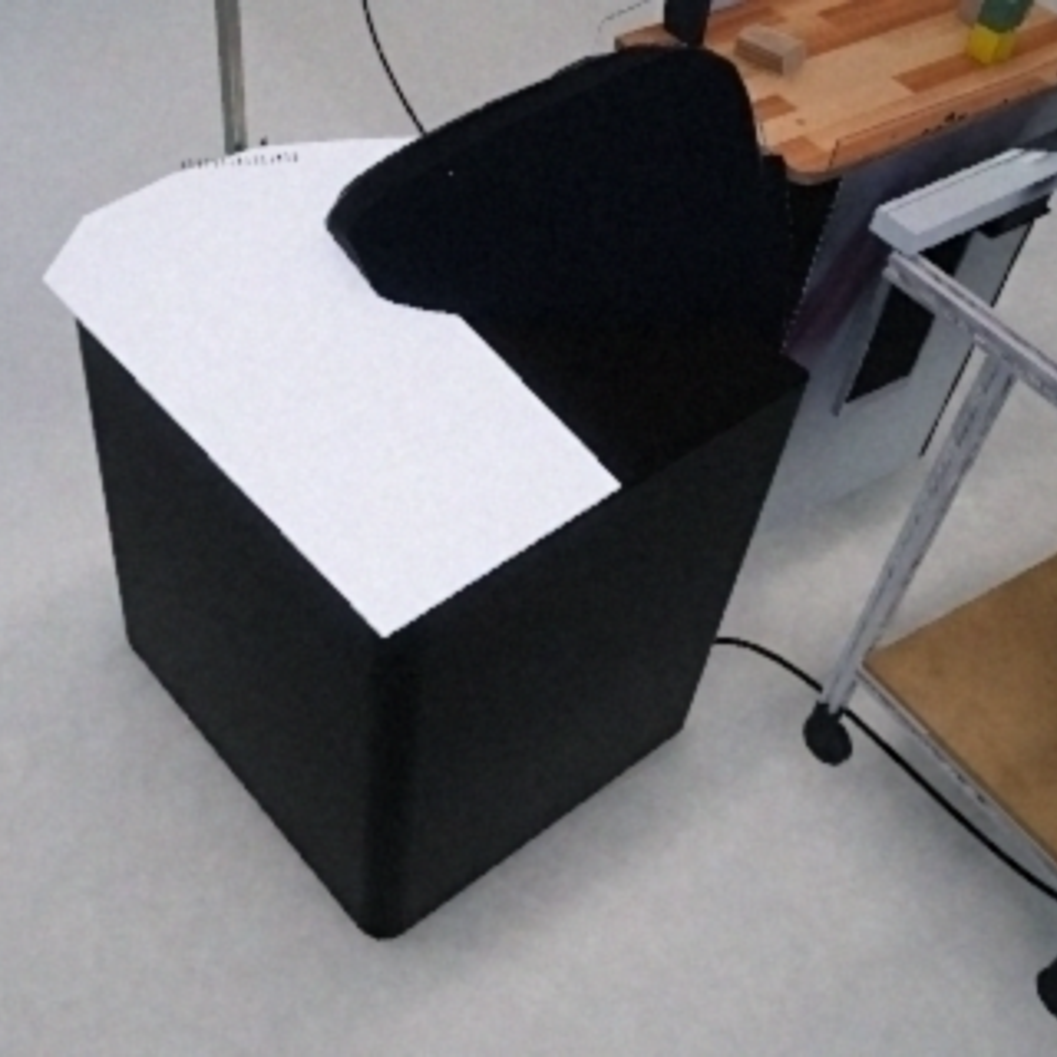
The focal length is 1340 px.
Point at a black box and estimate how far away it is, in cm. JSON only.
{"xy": [318, 497], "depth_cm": 92.1}
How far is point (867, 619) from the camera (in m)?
1.212
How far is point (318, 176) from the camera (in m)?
1.168
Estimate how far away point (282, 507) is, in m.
0.915
